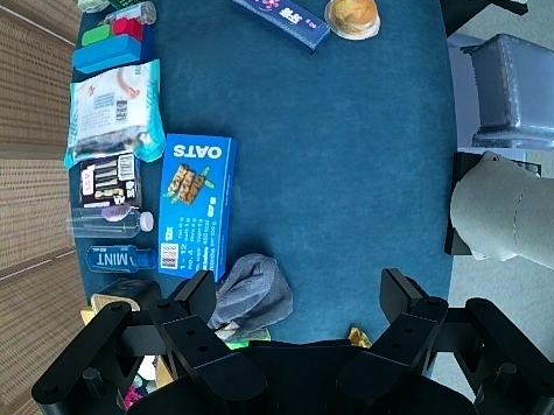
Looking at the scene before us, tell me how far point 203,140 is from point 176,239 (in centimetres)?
15.1

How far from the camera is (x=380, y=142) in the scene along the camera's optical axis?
16.52 inches

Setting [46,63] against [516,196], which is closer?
[516,196]

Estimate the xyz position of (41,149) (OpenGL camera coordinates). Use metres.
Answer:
(-0.973, 0.223, -0.909)

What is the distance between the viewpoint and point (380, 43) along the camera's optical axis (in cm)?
39.7

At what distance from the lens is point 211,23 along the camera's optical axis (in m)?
0.407

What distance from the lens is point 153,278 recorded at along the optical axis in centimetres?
47.0

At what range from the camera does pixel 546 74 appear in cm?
34.9

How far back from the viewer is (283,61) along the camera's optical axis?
1.348 feet

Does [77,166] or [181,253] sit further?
[77,166]

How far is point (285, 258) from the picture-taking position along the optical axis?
45.2 cm

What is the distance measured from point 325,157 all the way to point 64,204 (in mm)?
1293

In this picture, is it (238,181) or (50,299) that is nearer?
(238,181)

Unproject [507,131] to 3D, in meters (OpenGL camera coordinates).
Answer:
(0.421, 0.138, -0.401)

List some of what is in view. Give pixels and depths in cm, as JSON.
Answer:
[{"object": "plastic packet", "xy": [112, 114], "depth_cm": 37.9}, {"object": "blue snack box", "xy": [198, 239], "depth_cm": 41.7}, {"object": "clear bottle", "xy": [90, 226], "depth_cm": 40.9}]

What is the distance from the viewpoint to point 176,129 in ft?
1.424

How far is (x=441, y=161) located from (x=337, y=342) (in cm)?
43.4

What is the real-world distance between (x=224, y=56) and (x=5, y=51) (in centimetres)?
91.8
